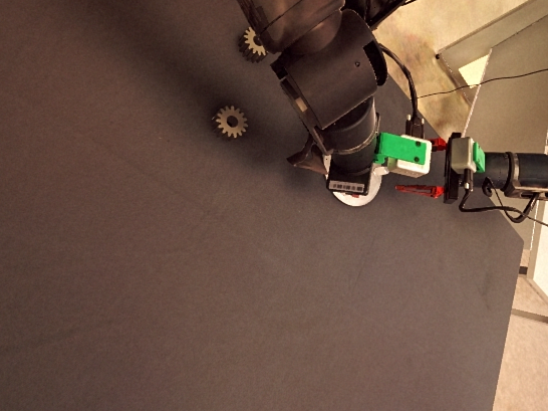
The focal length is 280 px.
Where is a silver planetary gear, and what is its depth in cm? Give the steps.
Location: (221, 124)
Edge pixels: (217, 112), (240, 135)
Apparent size = √((240 − 217)² + (135 − 112)²) = 33 px
Actual size ≈ 4.0 cm
Depth = focal length × actual size ÷ apparent size = 280 × 4.0 ÷ 33 = 33.9 cm
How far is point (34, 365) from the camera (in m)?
0.271
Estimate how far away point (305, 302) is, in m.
0.437
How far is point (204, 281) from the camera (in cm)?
36.0
